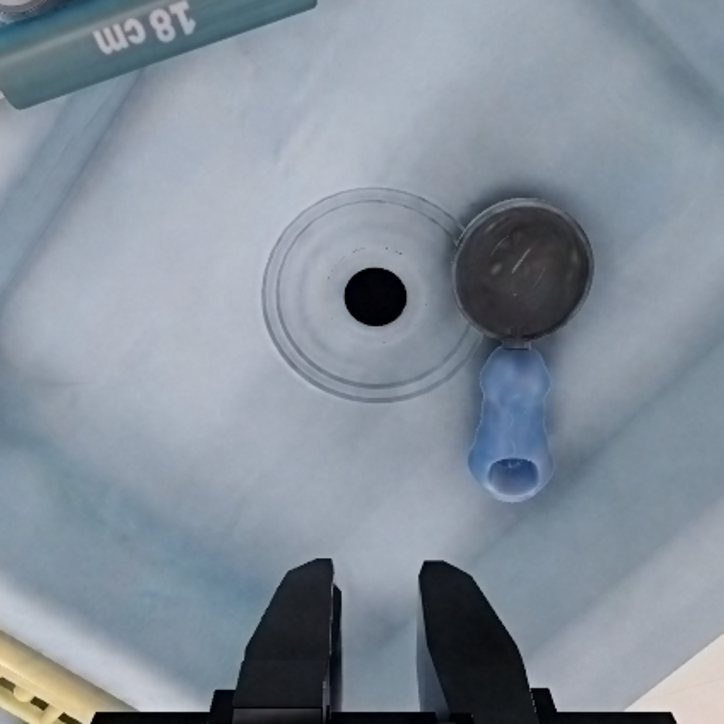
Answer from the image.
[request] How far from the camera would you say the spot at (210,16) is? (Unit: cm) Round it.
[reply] 14cm.
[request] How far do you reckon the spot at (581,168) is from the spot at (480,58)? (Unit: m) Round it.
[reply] 0.04m.
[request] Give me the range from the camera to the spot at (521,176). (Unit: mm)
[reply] 214mm.
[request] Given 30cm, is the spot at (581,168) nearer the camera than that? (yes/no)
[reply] Yes.
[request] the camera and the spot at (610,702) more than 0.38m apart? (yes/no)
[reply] No.
